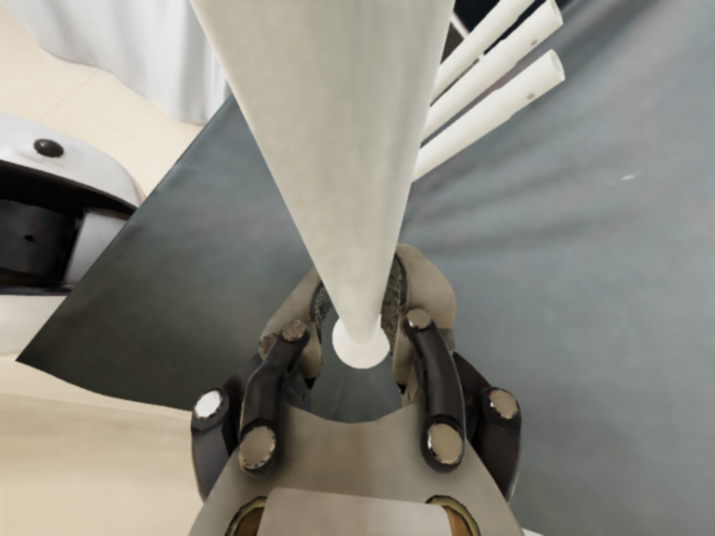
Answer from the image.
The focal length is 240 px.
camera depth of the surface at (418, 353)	72 mm
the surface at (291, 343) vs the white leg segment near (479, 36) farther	the white leg segment near (479, 36)
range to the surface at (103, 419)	155 mm
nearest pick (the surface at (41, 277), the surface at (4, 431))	the surface at (4, 431)
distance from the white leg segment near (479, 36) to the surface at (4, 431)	508 mm
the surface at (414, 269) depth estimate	87 mm
